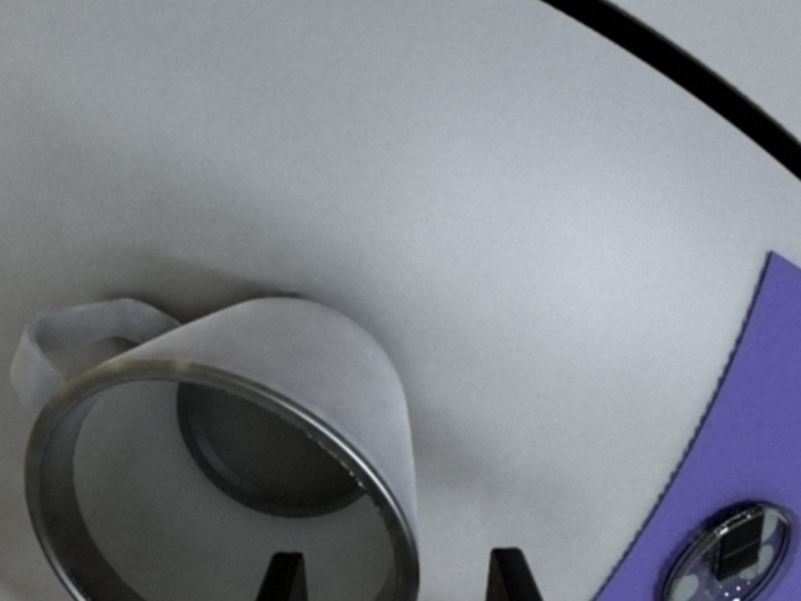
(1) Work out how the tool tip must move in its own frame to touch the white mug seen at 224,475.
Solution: Left by 2.5 in, down by 0.5 in, forward by 3.0 in
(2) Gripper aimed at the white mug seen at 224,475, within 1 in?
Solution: No
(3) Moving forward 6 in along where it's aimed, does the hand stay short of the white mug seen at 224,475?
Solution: No
